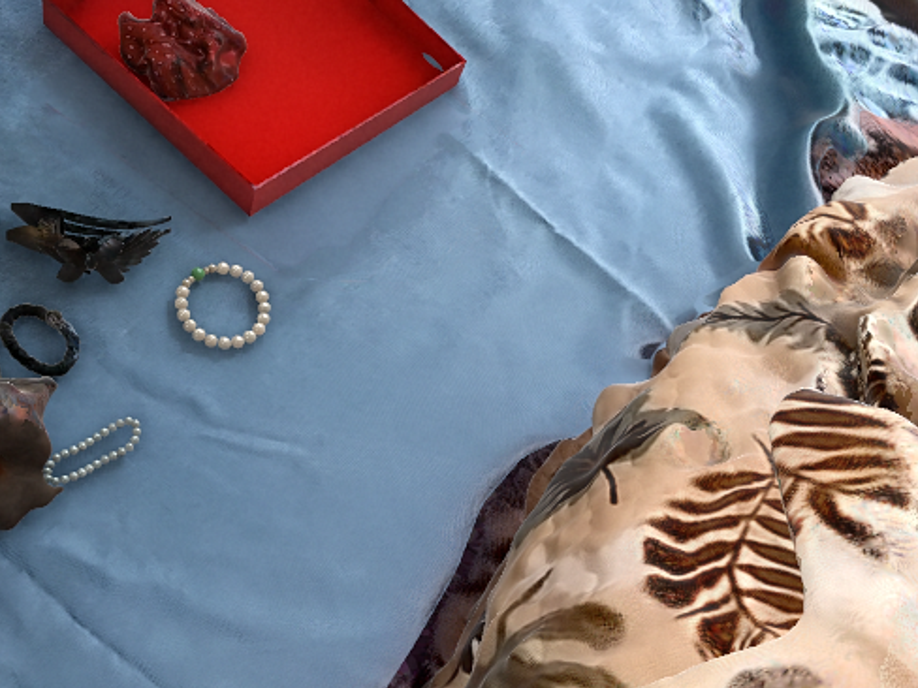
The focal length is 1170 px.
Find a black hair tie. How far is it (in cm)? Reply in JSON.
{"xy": [53, 314], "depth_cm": 82.1}
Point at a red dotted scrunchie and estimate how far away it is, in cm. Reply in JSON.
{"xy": [189, 66], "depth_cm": 92.2}
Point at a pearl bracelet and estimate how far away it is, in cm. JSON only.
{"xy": [194, 273], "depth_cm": 87.2}
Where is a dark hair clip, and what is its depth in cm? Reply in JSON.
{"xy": [85, 250], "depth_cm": 83.2}
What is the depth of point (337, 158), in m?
0.961
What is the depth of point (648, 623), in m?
0.603
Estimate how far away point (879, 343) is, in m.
0.771
